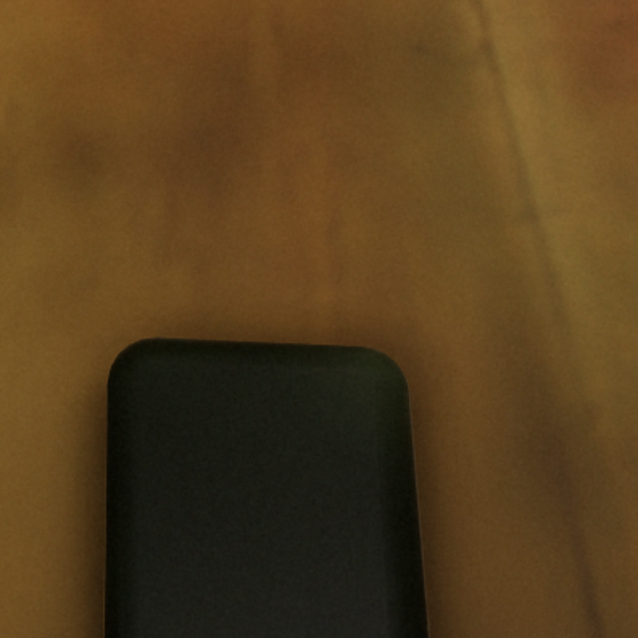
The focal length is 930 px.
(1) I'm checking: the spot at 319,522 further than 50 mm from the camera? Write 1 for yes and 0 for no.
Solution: 1
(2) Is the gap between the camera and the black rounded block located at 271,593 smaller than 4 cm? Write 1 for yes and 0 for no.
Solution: 0
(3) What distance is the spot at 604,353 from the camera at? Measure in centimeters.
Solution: 11.5 cm.
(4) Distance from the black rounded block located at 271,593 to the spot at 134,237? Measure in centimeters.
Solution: 5.2 cm.
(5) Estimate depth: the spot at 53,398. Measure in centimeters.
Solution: 11.0 cm.
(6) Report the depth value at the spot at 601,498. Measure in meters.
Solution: 0.108 m.
